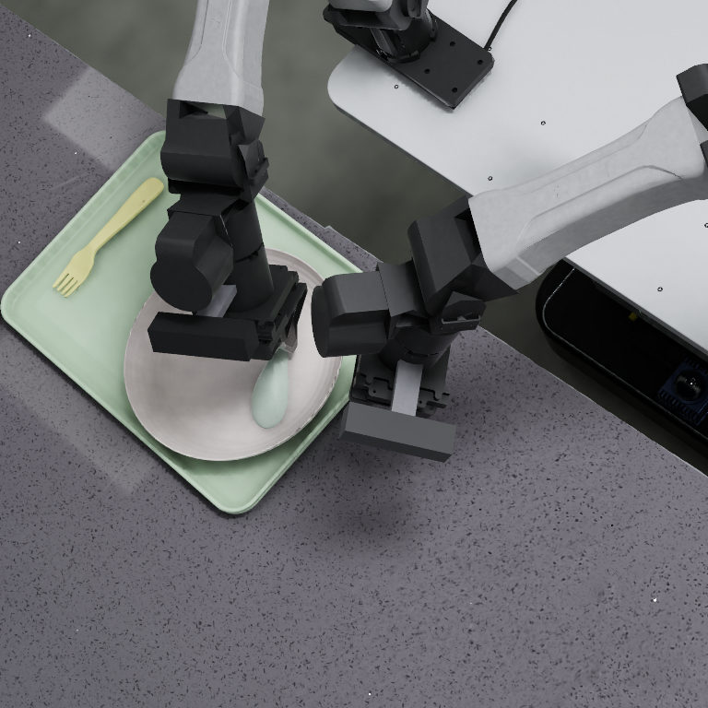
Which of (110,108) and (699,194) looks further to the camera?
(110,108)

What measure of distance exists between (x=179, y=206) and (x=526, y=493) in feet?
1.316

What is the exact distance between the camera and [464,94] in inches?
75.77

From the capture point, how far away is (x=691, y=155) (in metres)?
1.312

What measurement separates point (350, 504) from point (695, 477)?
0.312 meters

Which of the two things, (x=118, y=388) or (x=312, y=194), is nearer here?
(x=118, y=388)

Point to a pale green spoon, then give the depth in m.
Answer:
(274, 393), 1.732 m

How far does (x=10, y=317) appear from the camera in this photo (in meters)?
1.869

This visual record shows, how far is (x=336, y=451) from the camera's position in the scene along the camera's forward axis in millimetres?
1722

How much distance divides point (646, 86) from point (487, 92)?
0.166m

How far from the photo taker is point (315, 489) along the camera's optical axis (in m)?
1.712

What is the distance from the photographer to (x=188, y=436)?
1.758 meters

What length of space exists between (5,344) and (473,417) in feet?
1.628

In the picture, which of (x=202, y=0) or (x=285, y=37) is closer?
(x=202, y=0)

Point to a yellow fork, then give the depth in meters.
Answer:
(82, 257), 1.868 meters

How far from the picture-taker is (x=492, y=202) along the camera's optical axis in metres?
1.386

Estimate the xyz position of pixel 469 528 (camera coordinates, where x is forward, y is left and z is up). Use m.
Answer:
(1.656, -0.103, -0.156)

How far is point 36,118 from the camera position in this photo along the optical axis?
1970 millimetres

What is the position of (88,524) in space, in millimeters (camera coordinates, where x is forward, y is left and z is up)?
(1764, 253, -162)
